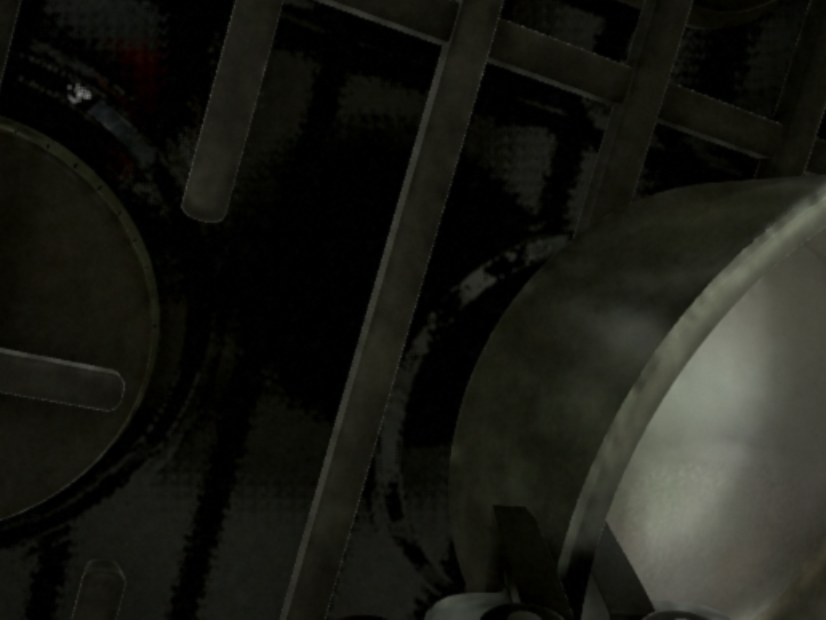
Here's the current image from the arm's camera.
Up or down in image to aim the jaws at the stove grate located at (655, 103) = up
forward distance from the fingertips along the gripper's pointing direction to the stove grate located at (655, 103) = 9.6 cm
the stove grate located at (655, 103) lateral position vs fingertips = right: 4.2 cm
